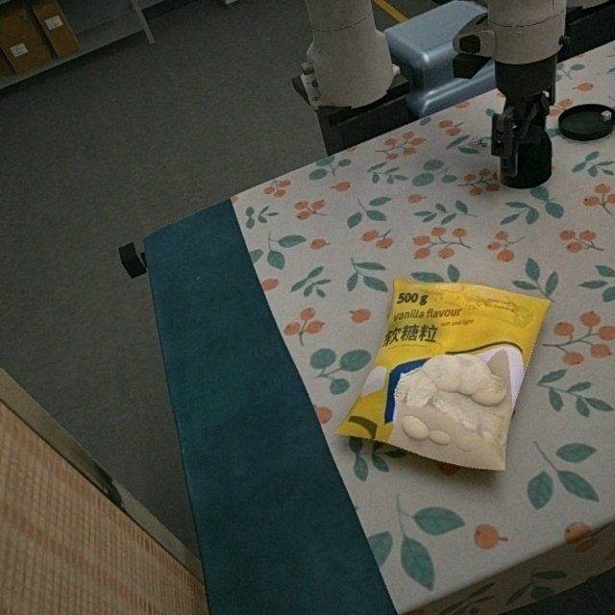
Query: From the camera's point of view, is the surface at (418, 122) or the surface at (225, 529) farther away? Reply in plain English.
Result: The surface at (418, 122), by depth.
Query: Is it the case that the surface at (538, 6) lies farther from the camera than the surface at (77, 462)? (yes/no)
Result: Yes.
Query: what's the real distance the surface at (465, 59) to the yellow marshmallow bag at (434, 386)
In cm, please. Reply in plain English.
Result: Around 43.7cm, point to point.
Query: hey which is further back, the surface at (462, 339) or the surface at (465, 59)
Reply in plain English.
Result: It's the surface at (465, 59).
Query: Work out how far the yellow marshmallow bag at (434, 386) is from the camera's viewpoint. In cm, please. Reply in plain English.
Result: About 59.8cm from the camera.
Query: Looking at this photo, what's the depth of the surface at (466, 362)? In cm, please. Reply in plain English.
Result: Its depth is about 60.8cm.
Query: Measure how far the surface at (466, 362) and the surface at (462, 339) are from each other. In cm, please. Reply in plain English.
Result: Around 3.6cm.
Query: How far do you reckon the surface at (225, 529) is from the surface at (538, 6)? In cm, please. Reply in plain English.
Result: Best guess: 67.1cm.
